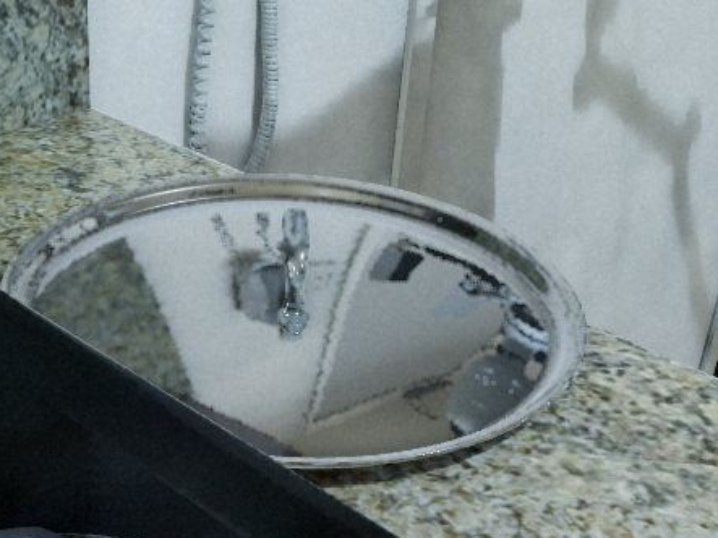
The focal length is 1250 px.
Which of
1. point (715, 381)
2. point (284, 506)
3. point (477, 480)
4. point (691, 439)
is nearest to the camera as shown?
point (284, 506)

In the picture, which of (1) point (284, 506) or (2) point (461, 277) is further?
(2) point (461, 277)

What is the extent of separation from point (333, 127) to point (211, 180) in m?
0.43

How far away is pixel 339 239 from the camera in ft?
2.40

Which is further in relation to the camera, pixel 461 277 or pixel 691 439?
pixel 461 277

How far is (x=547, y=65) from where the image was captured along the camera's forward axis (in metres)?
1.50

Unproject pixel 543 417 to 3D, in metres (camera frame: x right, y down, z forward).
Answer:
(0.088, 0.072, 0.618)

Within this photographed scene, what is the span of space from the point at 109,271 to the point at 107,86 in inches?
12.84

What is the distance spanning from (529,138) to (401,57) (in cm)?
31.5

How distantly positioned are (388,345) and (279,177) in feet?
0.71

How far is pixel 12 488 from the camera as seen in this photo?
17.45 inches

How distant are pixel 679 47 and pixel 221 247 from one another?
3.903 feet

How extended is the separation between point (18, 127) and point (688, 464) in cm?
52.9

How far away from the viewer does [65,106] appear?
916mm

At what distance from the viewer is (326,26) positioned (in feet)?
3.79

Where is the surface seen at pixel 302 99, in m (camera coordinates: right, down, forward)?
(-0.053, -0.156, 1.164)

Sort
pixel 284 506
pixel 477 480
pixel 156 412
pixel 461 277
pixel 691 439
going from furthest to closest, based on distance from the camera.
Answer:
1. pixel 461 277
2. pixel 691 439
3. pixel 477 480
4. pixel 156 412
5. pixel 284 506

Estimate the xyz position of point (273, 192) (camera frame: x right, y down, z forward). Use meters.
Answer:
(-0.056, -0.050, 0.809)

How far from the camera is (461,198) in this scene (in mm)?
1457

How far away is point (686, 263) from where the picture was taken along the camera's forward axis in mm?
2066

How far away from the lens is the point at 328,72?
3.869 feet

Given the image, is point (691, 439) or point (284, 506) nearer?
point (284, 506)

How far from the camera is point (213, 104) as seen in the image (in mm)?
1072
